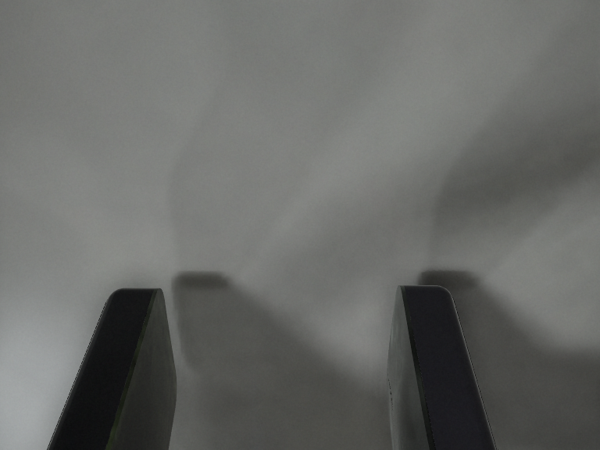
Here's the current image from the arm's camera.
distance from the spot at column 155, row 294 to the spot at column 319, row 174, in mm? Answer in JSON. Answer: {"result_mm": 27}
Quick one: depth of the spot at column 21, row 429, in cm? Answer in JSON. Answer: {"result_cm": 11.6}
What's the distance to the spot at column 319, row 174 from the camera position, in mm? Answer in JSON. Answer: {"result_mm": 86}
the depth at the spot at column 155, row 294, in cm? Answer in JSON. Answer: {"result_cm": 8.1}
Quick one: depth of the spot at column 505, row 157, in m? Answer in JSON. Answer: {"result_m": 0.085}
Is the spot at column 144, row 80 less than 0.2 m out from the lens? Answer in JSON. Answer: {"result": true}
